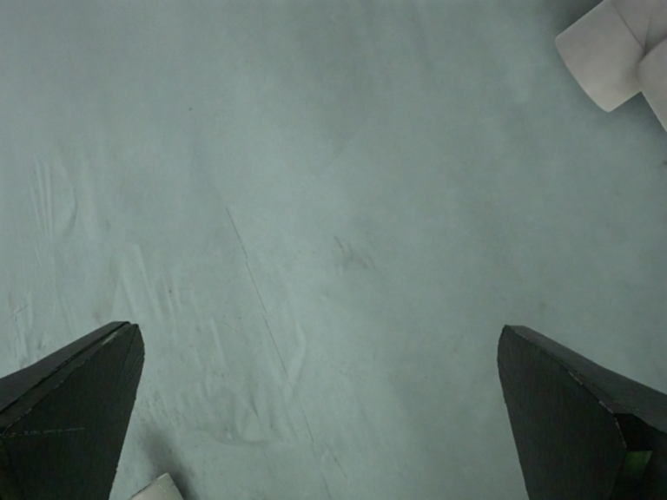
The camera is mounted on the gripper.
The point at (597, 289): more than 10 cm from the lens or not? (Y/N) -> Y
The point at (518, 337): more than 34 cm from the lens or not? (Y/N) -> N
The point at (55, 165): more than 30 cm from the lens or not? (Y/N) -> Y
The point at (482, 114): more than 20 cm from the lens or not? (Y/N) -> Y
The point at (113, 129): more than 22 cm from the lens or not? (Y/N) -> Y
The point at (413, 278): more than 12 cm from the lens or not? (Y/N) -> Y
